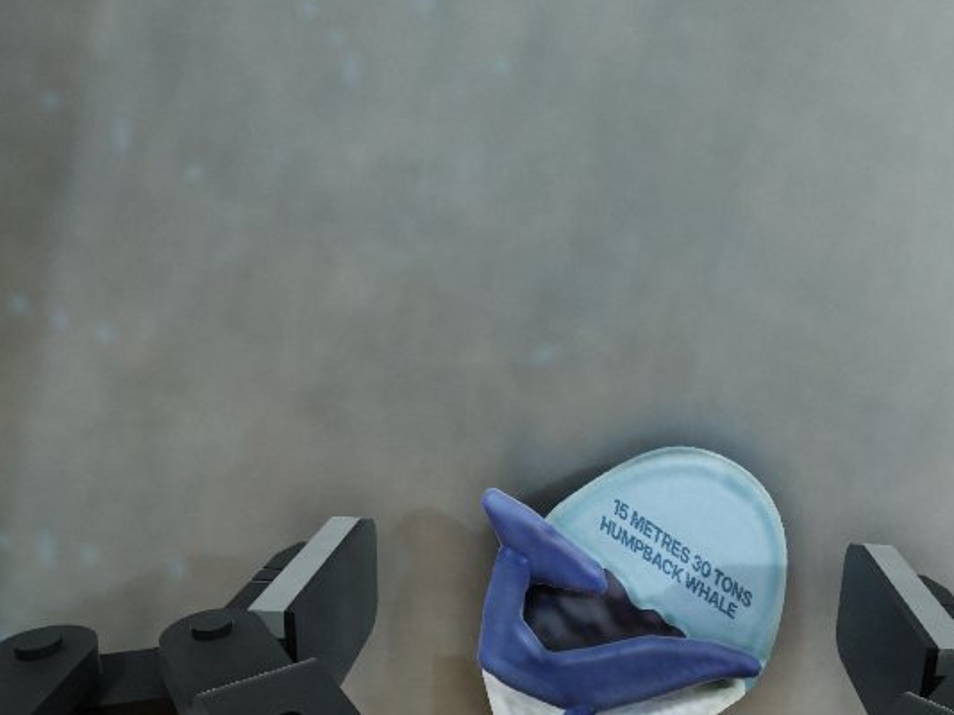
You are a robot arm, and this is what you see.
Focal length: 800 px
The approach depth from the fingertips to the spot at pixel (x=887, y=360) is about 0.011 meters.
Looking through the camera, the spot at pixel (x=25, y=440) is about 0.164 meters away.
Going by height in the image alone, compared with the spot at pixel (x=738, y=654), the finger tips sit higher.
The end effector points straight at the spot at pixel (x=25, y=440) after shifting 0.120 meters left and 0.019 meters up.
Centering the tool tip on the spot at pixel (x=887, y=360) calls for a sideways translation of 0.052 meters right.
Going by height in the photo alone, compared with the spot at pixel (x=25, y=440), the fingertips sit lower.
